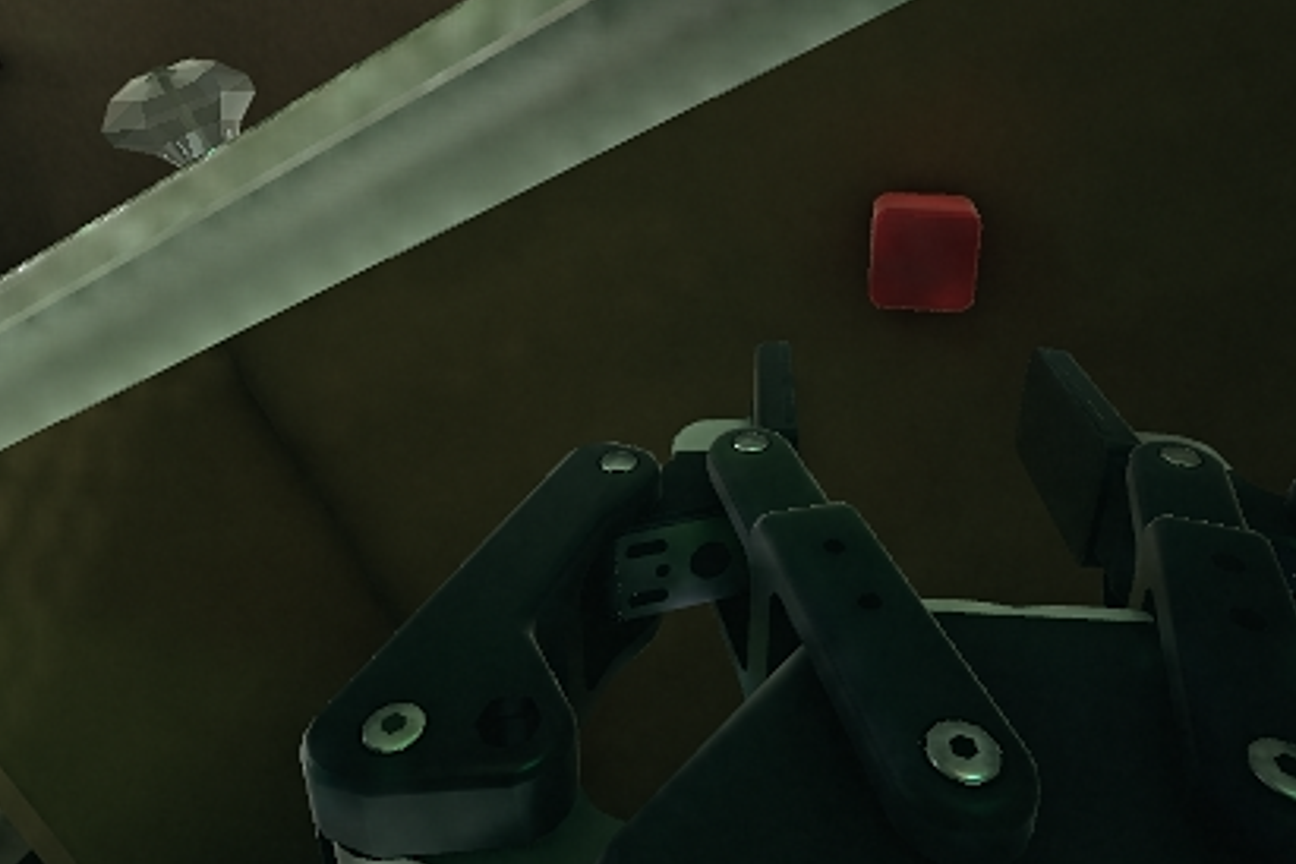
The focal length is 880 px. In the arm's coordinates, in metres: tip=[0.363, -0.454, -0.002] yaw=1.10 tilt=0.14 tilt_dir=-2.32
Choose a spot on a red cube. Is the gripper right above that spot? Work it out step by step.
Red cube: pixel (906, 250)
Going straight down, the gripper lands at: (895, 298)
Error right in the image ≈ 0.001 m
Error up in the image ≈ 0.013 m
Image right, in the arm's axes = (cos(yaw), sin(yaw)) = (cos(1.10), sin(1.10)) = (0.454, 0.891)
Image up, in the arm's axes = (-sin(yaw), cos(yaw)) = (-0.891, 0.454)
Move = error right × image right + error up × image up = 0.001 × (0.454, 0.891) + 0.013 × (-0.891, 0.454) = (-0.011, 0.007) m
Goal = tip + move = (0.363, -0.454) + (-0.011, 0.007) = (0.352, -0.447) m
Length of the move = √((-0.011)² + 0.007²) = 0.013 m
Lined up (within 0.02 m)? 0.013 < 0.02, so yes
